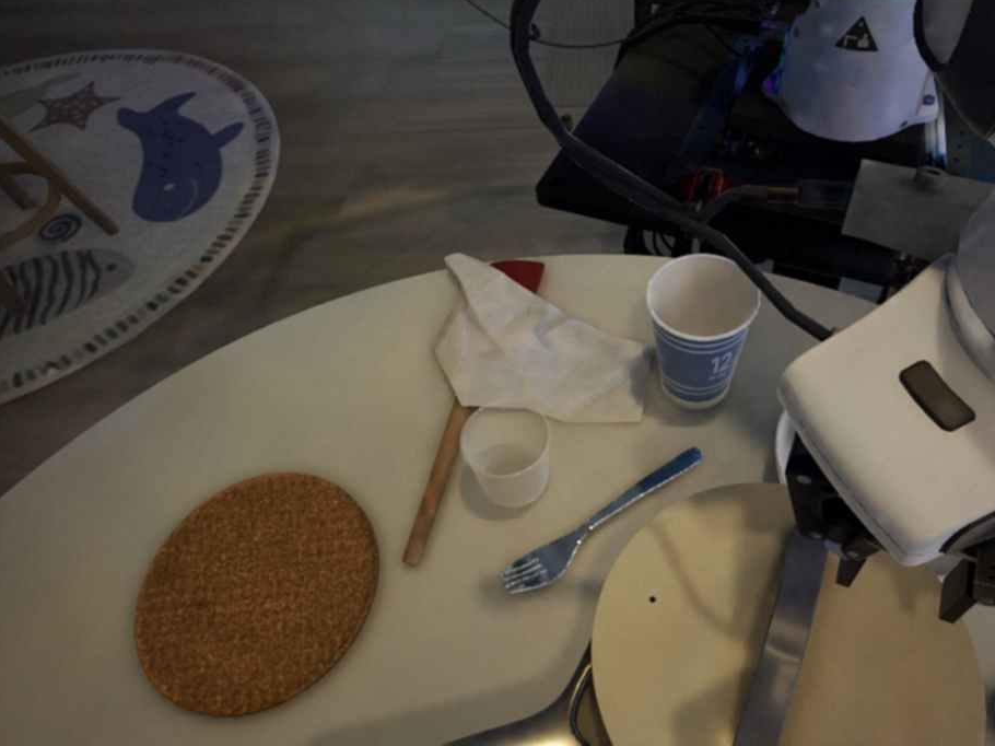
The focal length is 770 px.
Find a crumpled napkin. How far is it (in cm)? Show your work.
Position in the image: (603, 376)
Opposite edges: (442, 326), (650, 359)
Span in pixels = √((650 - 442)² + (359 - 326)²) = 211 px
Actual span ≈ 19.8 cm
Distance from the camera = focal length × actual span / span in pixels = 770 × 19.8 / 211 = 72.3 cm
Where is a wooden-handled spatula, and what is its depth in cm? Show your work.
Position in the image: (435, 492)
Opposite edges: (410, 565), (463, 405)
Span in pixels = √((463 - 410)² + (565 - 405)²) = 169 px
Actual span ≈ 14.3 cm
Distance from the camera = focal length × actual span / span in pixels = 770 × 14.3 / 169 = 65.2 cm
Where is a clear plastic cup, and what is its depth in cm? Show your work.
Position in the image: (510, 464)
Opposite edges: (505, 399), (505, 506)
Span in pixels = 506 - 399 = 107 px
Actual span ≈ 8.5 cm
Distance from the camera = focal length × actual span / span in pixels = 770 × 8.5 / 107 = 61.2 cm
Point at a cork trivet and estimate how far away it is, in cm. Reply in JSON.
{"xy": [237, 631], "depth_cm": 56.3}
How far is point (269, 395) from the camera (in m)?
0.715
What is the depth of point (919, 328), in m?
0.224
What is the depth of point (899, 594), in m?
0.428
